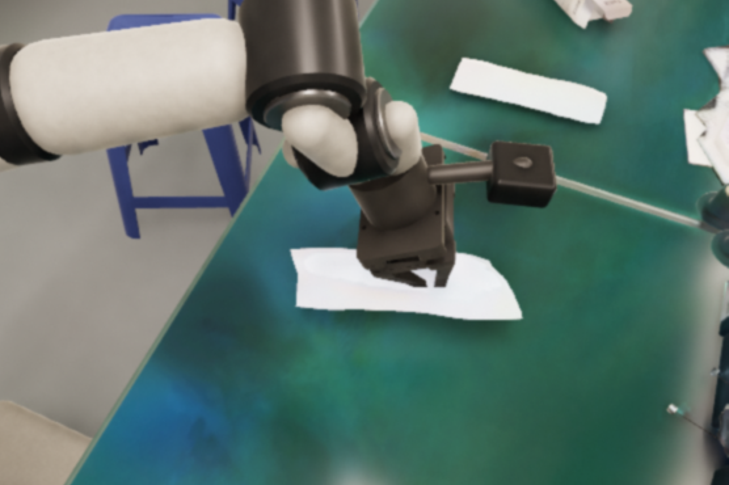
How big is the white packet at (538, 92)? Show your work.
Real span ≈ 17.8 cm
Endpoints: (456, 72), (604, 108)
Span in the image = √((604 − 456)² + (108 − 72)²) = 152 px
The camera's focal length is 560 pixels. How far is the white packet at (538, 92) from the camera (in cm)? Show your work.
Distance = focal length × real span ÷ span in the image = 560 × 17.8 ÷ 152 = 65.6 cm
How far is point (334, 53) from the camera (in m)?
0.27
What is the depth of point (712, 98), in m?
0.69
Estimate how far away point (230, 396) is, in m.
0.49
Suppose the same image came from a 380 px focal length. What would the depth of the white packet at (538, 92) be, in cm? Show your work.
Distance = focal length × real span ÷ span in the image = 380 × 17.8 ÷ 152 = 44.5 cm
